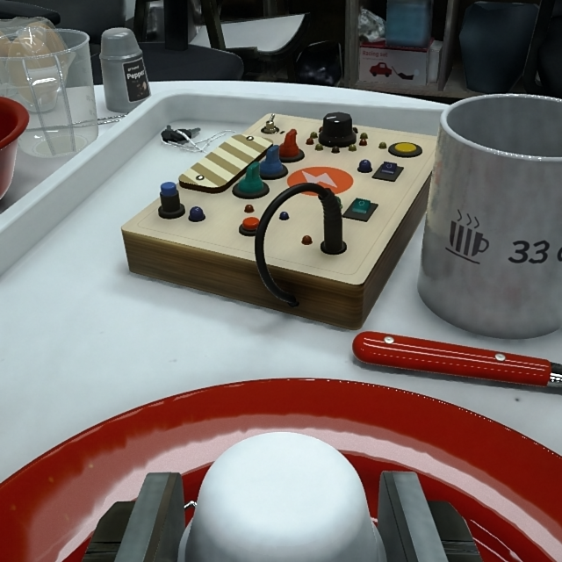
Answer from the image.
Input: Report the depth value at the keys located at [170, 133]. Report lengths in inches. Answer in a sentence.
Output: The depth is 21in.
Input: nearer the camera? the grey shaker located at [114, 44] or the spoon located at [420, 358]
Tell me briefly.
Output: Going with the spoon.
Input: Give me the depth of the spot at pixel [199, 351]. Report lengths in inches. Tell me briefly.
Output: Estimated at 12in.
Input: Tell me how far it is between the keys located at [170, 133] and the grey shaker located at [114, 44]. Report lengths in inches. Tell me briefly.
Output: roughly 5in
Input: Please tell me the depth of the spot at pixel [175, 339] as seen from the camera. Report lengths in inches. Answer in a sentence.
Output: The depth is 13in.
